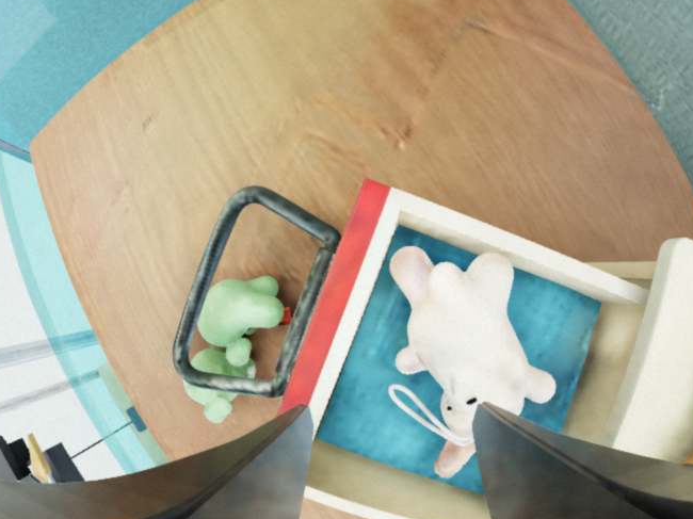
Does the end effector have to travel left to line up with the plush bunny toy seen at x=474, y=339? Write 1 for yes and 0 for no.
0
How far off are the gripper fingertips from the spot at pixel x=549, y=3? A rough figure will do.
26 cm, roughly.
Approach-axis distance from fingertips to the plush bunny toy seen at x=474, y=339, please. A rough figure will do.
About 3 cm, forward only.
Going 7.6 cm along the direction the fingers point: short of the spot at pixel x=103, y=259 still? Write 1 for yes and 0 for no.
1
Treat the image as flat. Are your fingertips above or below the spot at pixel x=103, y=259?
In the image, the fingertips are below the spot at pixel x=103, y=259.
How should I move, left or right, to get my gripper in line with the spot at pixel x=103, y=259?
left
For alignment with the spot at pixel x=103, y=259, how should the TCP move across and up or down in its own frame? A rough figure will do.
The gripper should go 18 cm left and 3 cm down.
